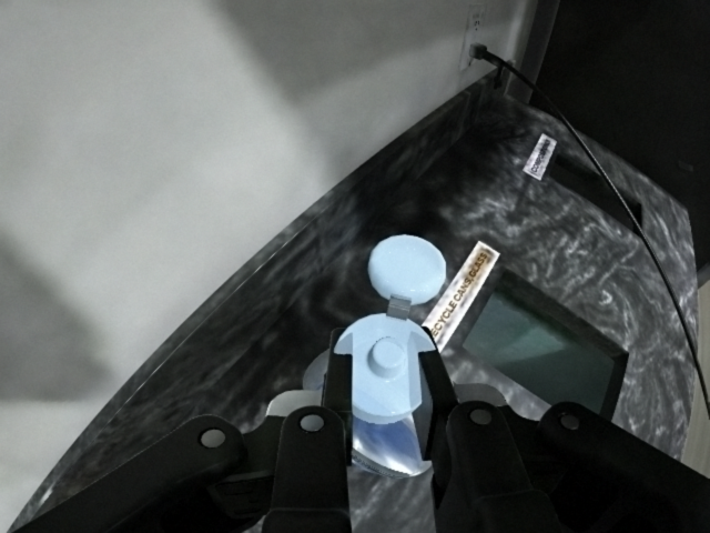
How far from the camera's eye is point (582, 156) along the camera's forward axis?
56.7cm

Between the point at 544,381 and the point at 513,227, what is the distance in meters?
0.380

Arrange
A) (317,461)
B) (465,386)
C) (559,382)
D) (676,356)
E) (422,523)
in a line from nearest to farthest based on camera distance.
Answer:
(317,461)
(465,386)
(422,523)
(676,356)
(559,382)

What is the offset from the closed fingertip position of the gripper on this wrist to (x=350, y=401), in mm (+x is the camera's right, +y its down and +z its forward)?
(-9, 0, -37)

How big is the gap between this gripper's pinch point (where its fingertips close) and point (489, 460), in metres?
0.059

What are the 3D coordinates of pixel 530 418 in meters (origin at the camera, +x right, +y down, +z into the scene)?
(0.196, 0.168, 0.291)

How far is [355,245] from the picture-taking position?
41.8cm

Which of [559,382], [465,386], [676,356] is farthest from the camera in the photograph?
[559,382]

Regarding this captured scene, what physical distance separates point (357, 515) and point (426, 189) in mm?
444

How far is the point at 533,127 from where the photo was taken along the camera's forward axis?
614 millimetres

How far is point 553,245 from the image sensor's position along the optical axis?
0.422 m

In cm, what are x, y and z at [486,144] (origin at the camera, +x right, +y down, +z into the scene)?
(25.6, -23.7, 55.7)

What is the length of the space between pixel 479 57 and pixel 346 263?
38.5cm

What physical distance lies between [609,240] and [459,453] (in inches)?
22.79

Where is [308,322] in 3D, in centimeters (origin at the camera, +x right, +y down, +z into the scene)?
(-5.2, 6.4, 35.8)

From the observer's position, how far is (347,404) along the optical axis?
6.4 cm

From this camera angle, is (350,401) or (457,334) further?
(457,334)

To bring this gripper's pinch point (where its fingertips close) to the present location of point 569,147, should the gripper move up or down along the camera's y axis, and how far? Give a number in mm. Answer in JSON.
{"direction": "up", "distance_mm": 301}

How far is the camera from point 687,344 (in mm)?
317

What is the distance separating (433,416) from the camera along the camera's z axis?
0.064m

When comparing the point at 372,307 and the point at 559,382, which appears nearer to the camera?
the point at 372,307

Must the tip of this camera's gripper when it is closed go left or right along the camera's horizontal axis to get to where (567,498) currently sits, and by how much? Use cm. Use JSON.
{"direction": "right", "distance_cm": 4.2}

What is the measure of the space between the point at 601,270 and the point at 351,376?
0.508 metres

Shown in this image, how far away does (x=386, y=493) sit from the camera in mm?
256

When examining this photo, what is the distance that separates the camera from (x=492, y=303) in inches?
21.44

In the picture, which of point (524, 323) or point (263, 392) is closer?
point (263, 392)

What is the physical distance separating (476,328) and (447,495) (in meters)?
0.629
